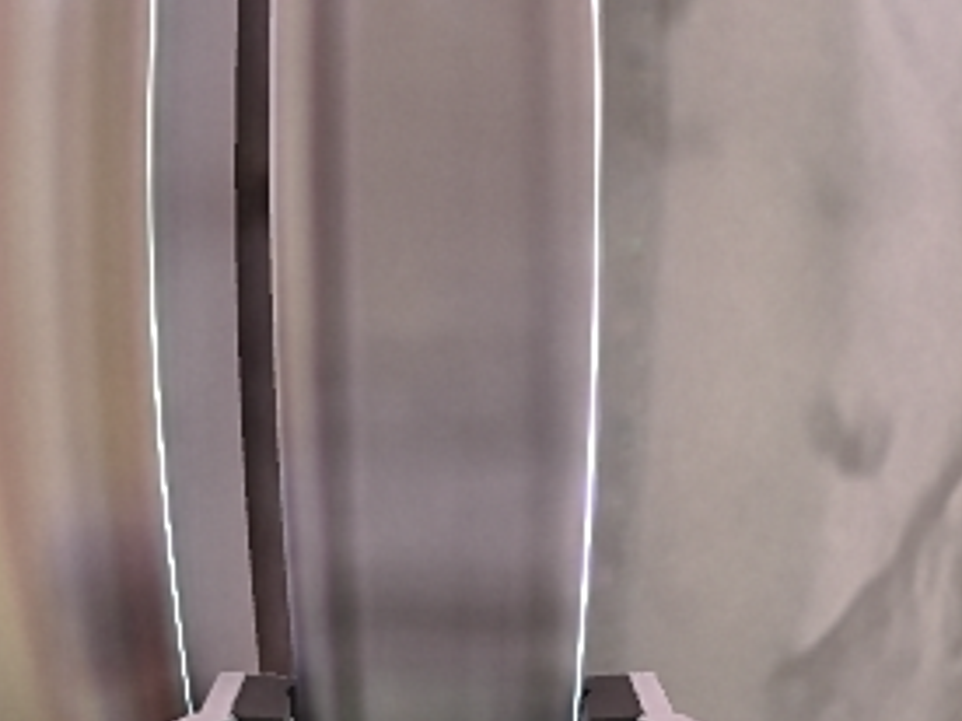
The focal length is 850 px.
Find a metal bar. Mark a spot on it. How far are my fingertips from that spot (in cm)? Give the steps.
Where the fingertips would meet: pixel (437, 706), depth ≈ 15.0 cm
Metal bar: pixel (456, 155), depth ≈ 12.1 cm
Ahead = object depth − fingertip depth = 12.1 − 15.0 = -2.9 cm
Right of the fingertips ≈ 0.3 cm
Down from the fingertips ≈ -9.4 cm
Total distance = √(ahead² + right² + down²) = √((-2.9)² + 0.3² + (-9.4)²) = 9.8 cm
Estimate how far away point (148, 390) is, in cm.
12.7
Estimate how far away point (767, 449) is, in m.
0.182
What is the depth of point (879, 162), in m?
0.170
